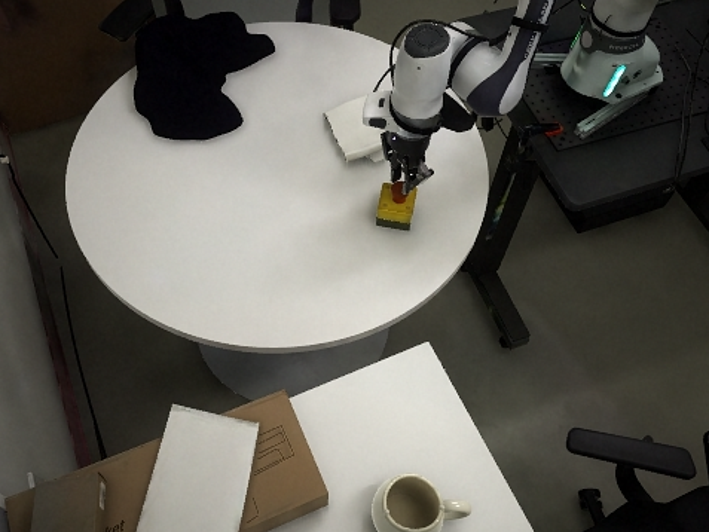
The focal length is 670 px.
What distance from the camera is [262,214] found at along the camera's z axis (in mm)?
1387

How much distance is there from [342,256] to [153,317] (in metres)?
0.380

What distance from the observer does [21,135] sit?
244.0 cm

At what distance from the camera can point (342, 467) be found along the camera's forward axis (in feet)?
3.680

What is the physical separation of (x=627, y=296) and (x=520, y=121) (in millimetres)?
980

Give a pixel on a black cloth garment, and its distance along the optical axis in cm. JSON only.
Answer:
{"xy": [164, 61], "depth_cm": 151.0}

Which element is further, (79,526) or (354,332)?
(354,332)

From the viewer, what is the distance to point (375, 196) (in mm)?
1424

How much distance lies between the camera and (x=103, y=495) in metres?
0.987

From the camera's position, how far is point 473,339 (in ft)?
6.833

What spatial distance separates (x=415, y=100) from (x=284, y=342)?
491mm

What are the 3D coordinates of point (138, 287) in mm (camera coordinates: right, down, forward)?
(-413, 41, 1283)

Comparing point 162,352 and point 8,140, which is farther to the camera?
point 8,140

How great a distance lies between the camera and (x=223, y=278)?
1.302 m

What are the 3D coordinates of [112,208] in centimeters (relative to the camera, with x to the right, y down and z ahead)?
(-49.9, -11.8, 137.8)

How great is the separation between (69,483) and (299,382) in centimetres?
103.5

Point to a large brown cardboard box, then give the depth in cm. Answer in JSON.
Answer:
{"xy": [280, 459], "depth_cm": 104.2}

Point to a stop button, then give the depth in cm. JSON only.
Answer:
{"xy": [400, 207], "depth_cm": 134.6}

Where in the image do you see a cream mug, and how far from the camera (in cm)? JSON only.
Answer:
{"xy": [410, 498], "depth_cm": 109.3}

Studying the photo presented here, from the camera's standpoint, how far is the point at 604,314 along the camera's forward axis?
7.057 feet

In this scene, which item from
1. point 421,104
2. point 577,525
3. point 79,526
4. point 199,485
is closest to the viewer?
point 79,526
